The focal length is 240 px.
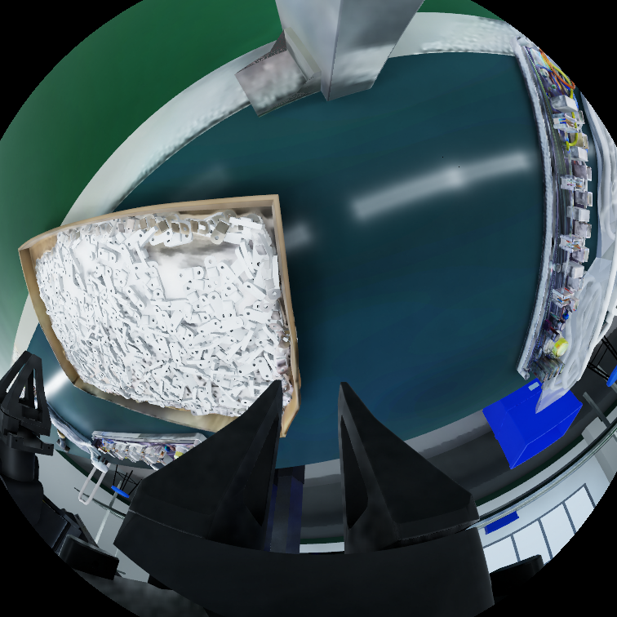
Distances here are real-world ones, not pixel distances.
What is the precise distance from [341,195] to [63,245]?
0.770ft

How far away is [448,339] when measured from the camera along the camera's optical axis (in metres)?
0.182

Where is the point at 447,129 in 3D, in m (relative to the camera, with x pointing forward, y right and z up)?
(0.110, 0.092, 0.119)

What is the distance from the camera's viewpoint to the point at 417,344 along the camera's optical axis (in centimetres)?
18.5

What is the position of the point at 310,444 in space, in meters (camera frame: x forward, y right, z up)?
(0.254, 0.003, -0.160)

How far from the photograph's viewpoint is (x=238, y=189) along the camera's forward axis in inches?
5.35

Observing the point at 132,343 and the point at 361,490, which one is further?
the point at 132,343

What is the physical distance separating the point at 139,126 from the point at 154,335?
16.2cm

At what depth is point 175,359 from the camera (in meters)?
0.170

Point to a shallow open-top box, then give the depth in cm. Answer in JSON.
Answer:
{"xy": [183, 419], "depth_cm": 19.6}

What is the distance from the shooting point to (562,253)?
0.404 feet

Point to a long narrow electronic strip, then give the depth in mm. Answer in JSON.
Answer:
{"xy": [110, 441], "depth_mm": 292}

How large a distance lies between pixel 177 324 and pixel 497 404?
66.12 inches

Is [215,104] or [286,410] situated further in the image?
[286,410]

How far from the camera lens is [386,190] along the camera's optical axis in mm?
134

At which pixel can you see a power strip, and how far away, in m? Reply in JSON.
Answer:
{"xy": [557, 262], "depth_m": 0.127}

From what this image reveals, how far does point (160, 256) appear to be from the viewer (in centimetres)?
13.5

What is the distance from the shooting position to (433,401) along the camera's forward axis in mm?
218

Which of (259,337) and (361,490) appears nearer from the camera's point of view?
(361,490)

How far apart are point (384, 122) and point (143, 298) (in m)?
0.203
